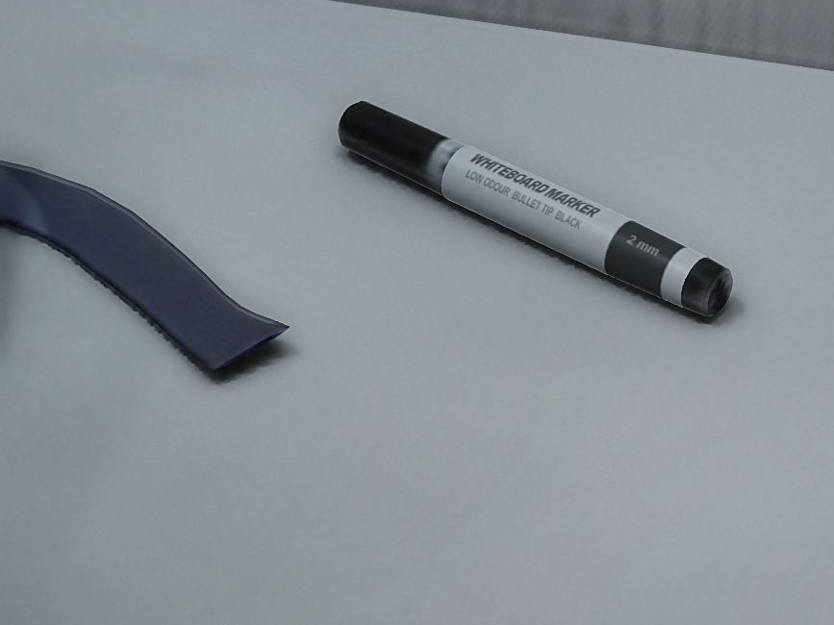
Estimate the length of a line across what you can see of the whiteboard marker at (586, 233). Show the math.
Physical span ≈ 1.8 cm
Edges: (574, 259), (600, 205)
Span in the image = √((600 − 574)² + (259 − 205)²) = 60 px
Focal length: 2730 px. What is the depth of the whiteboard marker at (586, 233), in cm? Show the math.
Depth = focal length × physical span ÷ span in the image = 2730 × 1.8 ÷ 60 = 81.9 cm
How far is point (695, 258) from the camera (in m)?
0.81
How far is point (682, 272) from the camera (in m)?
0.81
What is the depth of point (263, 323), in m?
0.79
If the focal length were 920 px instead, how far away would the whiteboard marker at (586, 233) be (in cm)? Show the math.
Depth = focal length × physical span ÷ span in the image = 920 × 1.8 ÷ 60 = 27.6 cm
